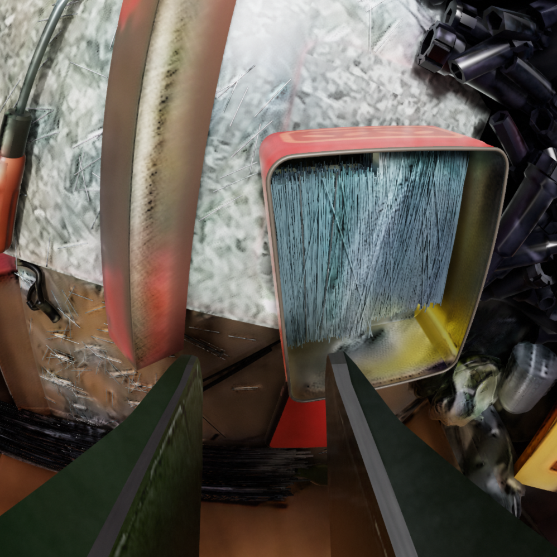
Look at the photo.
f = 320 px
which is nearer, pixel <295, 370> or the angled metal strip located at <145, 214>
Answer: The angled metal strip located at <145, 214> is closer.
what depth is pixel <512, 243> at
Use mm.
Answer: The depth is 129 millimeters.
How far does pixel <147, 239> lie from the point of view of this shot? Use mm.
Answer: The camera is 135 millimeters from pixel <147, 239>.
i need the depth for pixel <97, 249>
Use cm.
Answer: Around 15.7 centimeters.
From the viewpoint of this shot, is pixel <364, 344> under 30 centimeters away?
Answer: Yes.
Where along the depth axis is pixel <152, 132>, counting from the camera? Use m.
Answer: About 0.109 meters.
